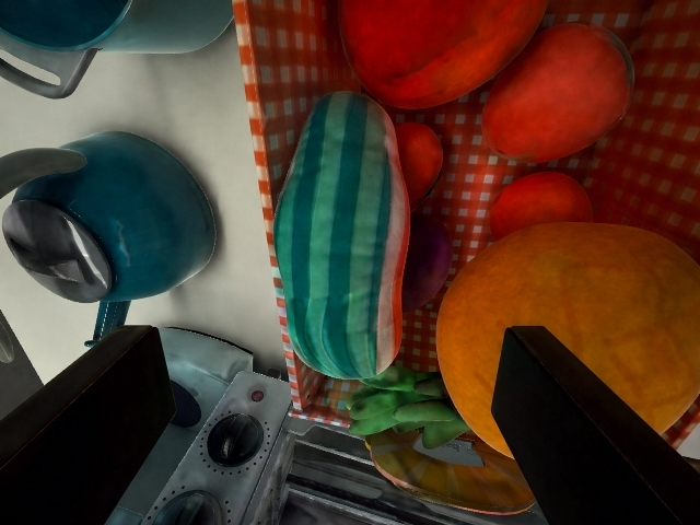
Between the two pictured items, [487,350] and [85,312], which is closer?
[487,350]

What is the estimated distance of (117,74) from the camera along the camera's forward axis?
8.52 inches

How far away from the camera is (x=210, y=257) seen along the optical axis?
0.269 metres

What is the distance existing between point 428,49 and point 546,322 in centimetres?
9.6

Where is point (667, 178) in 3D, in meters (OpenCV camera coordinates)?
(0.133, -0.035, 0.138)

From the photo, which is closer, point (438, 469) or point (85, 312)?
point (438, 469)

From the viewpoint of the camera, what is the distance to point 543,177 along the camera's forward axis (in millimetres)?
163

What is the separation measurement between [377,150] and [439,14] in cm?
4.3

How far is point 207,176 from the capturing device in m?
0.239

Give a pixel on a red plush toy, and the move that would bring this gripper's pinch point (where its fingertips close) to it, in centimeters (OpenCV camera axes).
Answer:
[552,93], offset (8.2, -8.4, 5.5)

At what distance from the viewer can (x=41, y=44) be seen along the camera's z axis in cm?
13.4

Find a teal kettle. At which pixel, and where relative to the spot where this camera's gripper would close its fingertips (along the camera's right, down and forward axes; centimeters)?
[166, 238], offset (-11.7, -3.5, 14.5)

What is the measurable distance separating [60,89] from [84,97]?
0.377 feet

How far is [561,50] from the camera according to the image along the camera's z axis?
0.413ft

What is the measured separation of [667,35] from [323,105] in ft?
0.476

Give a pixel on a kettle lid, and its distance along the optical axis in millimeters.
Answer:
(57, 244), 188 millimeters

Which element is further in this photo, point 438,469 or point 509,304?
point 438,469

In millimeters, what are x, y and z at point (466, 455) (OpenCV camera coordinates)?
(88, 146, 250)

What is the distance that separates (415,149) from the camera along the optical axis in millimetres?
149

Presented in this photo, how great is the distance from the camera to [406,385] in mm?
161
